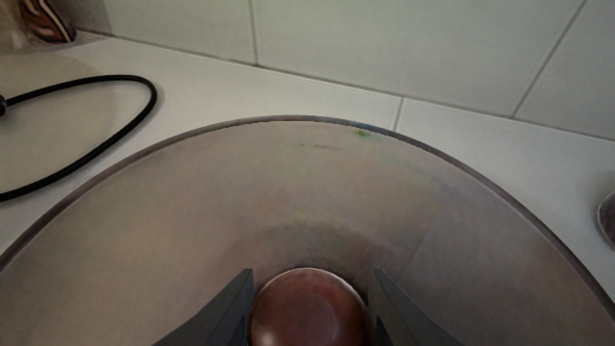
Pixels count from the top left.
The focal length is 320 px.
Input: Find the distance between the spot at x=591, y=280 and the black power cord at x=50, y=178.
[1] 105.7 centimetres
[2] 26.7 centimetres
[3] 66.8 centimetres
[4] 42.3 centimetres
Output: 4
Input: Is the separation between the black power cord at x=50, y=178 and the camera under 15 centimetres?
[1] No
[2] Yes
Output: 1
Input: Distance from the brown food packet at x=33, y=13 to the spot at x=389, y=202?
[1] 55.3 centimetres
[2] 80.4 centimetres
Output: 1
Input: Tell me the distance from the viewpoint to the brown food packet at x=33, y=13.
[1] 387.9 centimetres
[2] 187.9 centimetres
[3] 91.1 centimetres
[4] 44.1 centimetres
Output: 4
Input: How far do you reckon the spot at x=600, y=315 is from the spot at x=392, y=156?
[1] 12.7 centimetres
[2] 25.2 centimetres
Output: 1
